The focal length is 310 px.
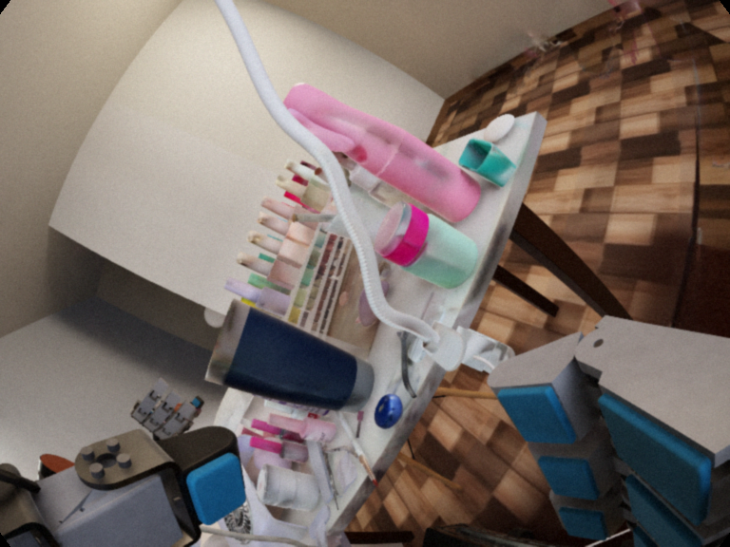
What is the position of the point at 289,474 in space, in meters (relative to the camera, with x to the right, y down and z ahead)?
(-0.092, 0.245, 0.313)

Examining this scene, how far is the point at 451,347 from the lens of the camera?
20.7 cm

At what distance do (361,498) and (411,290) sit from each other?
23.5 centimetres

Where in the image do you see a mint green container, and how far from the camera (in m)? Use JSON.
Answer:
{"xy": [428, 251], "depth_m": 0.237}

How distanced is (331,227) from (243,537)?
0.362 meters

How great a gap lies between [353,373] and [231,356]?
0.126 meters

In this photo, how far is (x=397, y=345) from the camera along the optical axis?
1.040ft

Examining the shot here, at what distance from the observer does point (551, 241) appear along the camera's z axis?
0.386 meters

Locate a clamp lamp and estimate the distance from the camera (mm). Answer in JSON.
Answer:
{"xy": [434, 342], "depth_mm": 222}

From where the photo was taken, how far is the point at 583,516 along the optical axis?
2.54 inches

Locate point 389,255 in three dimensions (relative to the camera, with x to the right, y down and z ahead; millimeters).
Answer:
(19, -14, 243)

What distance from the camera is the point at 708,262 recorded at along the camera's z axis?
45.4cm

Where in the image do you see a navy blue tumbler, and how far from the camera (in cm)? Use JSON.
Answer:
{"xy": [328, 369], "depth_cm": 29.6}

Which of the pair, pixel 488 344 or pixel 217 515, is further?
pixel 488 344

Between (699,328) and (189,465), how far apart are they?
976 millimetres

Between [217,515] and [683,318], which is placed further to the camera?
[683,318]

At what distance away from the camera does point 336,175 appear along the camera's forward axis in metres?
0.193

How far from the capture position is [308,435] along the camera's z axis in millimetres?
331

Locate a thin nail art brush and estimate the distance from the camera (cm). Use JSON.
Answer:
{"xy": [361, 460], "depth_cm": 26.4}

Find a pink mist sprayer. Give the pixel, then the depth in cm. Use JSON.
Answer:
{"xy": [380, 142], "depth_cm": 25.0}

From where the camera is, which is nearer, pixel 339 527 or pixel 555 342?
pixel 555 342

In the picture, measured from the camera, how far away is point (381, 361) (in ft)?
1.087
